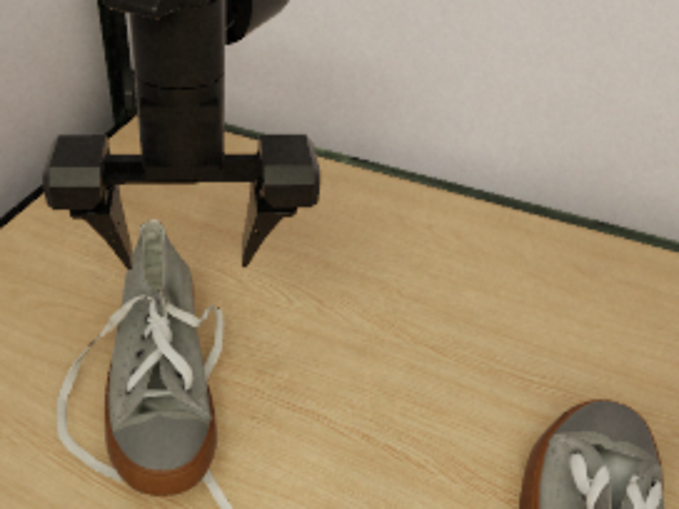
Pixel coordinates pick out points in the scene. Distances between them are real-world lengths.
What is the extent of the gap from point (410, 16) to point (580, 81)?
0.180 m

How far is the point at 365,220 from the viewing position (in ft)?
2.483

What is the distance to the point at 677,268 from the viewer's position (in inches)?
29.48

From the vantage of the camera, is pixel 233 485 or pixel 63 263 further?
pixel 63 263

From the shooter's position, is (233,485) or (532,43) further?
(532,43)

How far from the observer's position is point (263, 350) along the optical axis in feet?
1.933

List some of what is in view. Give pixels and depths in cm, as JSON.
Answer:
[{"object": "grey shoe", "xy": [168, 432], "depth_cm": 45.4}]

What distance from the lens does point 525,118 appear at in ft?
2.506

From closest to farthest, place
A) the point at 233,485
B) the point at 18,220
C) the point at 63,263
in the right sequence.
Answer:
the point at 233,485 → the point at 63,263 → the point at 18,220

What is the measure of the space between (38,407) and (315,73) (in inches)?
19.77

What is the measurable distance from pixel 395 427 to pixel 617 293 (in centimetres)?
29.6

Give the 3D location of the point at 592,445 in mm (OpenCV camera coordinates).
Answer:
(180, 142, 502)

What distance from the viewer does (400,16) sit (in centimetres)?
74.4

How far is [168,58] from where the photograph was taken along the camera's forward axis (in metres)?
0.387

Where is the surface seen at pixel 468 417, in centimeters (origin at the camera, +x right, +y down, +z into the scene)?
(10.3, 13.9, 56.0)

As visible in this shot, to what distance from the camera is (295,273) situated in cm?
67.6

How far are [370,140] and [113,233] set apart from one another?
1.456 feet

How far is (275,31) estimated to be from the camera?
0.798 meters
